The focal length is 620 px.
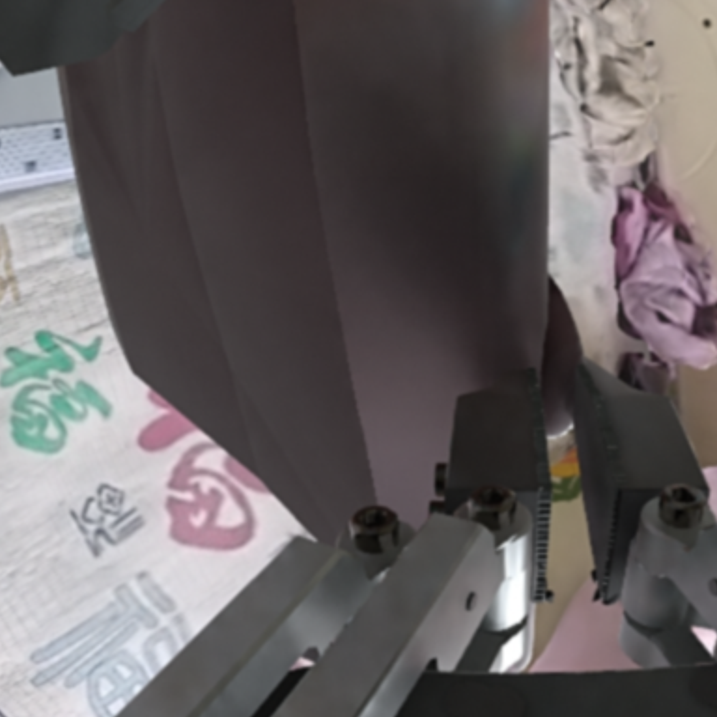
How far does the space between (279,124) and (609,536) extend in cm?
8.8

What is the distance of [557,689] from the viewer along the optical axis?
0.144 feet

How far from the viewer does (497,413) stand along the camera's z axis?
9.2cm

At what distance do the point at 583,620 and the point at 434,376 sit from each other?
716 millimetres

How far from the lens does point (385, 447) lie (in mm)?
137

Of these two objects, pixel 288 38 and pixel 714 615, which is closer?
pixel 714 615

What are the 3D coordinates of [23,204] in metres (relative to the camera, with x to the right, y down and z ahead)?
(-0.273, -0.119, 0.443)

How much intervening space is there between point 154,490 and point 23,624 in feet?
0.561

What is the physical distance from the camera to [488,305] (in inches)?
4.22

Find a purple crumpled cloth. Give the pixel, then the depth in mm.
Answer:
(643, 254), 1239 mm

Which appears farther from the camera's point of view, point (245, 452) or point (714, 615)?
point (245, 452)

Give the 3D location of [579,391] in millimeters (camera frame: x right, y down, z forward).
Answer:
(40, 6, 108)

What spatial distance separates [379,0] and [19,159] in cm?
45.6

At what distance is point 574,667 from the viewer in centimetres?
62.3

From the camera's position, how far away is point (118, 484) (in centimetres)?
51.4

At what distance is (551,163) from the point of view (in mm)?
1063

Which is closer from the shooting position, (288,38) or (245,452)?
(288,38)

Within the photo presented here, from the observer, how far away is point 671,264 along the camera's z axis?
1.267 metres
